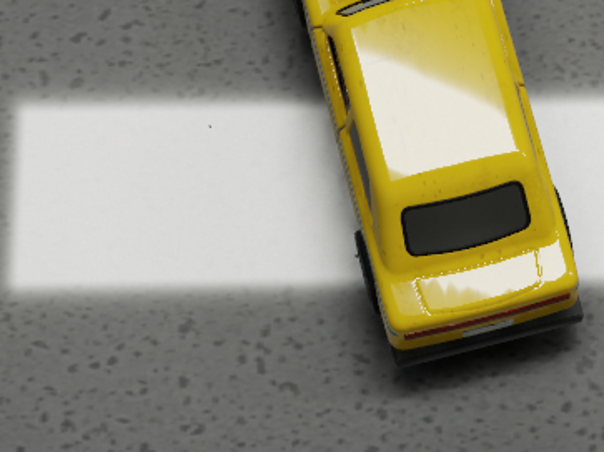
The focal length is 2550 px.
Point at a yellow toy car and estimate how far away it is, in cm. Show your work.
Pixel: (481, 211)
Opposite edges: (336, 138), (525, 90)
Apparent size = sqrt((525 - 336)**2 + (138 - 90)**2) = 195 px
True size ~ 4.1 cm
Distance from the camera = focal length * true size / apparent size = 2550 * 4.1 / 195 = 53.6 cm
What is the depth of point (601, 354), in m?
0.542
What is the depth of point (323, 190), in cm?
55.2
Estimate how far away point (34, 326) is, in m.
0.538
